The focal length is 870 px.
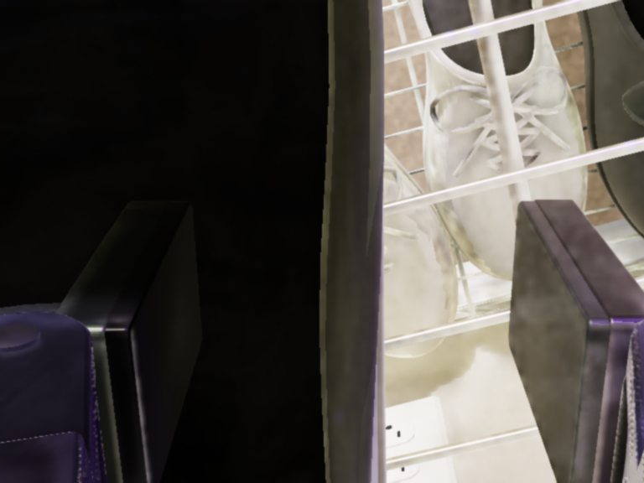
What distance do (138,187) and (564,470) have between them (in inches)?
3.22

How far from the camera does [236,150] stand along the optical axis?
0.136 m

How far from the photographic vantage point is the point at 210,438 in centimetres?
15.7

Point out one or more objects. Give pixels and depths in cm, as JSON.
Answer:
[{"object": "wire rack", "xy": [516, 178], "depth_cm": 17.4}]

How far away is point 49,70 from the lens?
131 millimetres

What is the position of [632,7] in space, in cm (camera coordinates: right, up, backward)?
(19.9, 15.0, -54.9)

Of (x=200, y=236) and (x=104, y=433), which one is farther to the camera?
(x=200, y=236)

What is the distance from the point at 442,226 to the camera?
2.023 ft

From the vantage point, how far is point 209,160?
13.7 cm

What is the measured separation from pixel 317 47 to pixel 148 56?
0.084 feet

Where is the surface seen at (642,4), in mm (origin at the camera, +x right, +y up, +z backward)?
(205, 151, -549)

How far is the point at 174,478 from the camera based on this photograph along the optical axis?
16.1 cm

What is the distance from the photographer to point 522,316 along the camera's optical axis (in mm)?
107

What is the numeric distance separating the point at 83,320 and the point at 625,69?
50.1 cm

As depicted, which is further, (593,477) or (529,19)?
(529,19)

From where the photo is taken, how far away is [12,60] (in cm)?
13.1

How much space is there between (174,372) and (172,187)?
4.7cm
